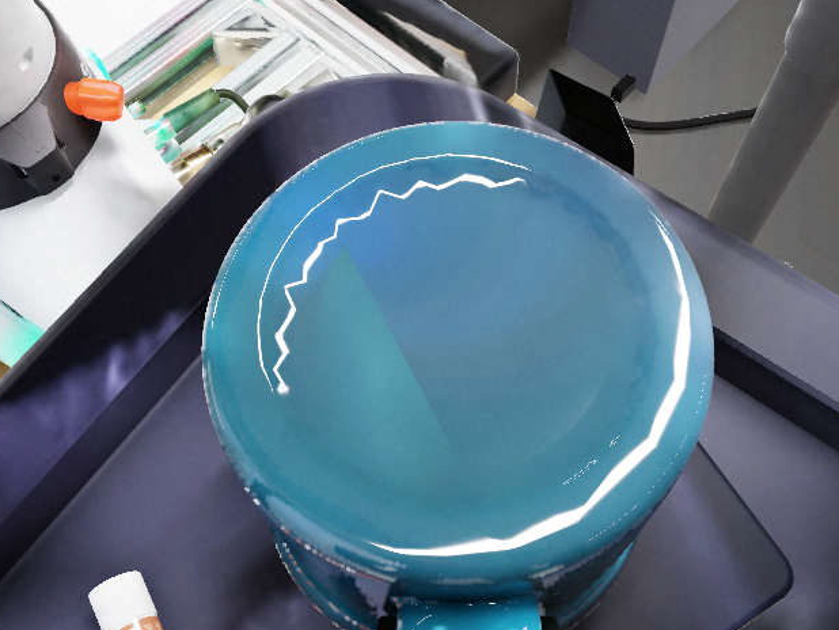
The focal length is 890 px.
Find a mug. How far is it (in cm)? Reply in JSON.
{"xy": [417, 451], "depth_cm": 15.5}
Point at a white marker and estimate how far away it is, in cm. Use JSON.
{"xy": [131, 595], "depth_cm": 30.4}
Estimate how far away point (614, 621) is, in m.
0.260
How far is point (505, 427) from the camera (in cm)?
15.7
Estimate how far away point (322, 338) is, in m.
0.164
